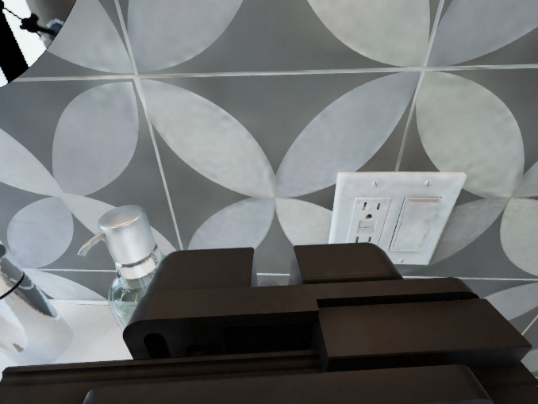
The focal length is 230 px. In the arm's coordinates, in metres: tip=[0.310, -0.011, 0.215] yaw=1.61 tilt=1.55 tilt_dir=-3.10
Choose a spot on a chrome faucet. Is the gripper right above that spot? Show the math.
Chrome faucet: pixel (30, 312)
Spot straight below the gripper: (271, 396)
Error right in the picture: about -0.241 m
Error up in the picture: about 0.052 m
Picture right, in the arm's axes = (cos(yaw), sin(yaw)) = (cos(1.61), sin(1.61)) = (-0.039, 0.999)
Picture up, in the arm's axes = (-sin(yaw), cos(yaw)) = (-0.999, -0.039)
Move = error right * picture right + error up * picture up = -0.241 * (-0.039, 0.999) + 0.052 * (-0.999, -0.039) = (-0.043, -0.243) m
Goal = tip + move = (0.310, -0.011) + (-0.043, -0.243) = (0.267, -0.254) m
Length of the move = sqrt((-0.043)^2 + (-0.243)^2) = 0.247 m
Lined up (within 0.02 m)? 0.247 >= 0.02, so no
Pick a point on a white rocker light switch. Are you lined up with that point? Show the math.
White rocker light switch: pixel (414, 218)
Spot straight below the gripper: (271, 396)
Error right in the picture: about 0.146 m
Error up in the picture: about 0.072 m
Picture right, in the arm's axes = (cos(yaw), sin(yaw)) = (cos(1.61), sin(1.61)) = (-0.039, 0.999)
Picture up, in the arm's axes = (-sin(yaw), cos(yaw)) = (-0.999, -0.039)
Move = error right * picture right + error up * picture up = 0.146 * (-0.039, 0.999) + 0.072 * (-0.999, -0.039) = (-0.078, 0.143) m
Goal = tip + move = (0.310, -0.011) + (-0.078, 0.143) = (0.232, 0.132) m
Length of the move = sqrt((-0.078)^2 + 0.143^2) = 0.163 m
Lined up (within 0.02 m)? 0.163 >= 0.02, so no
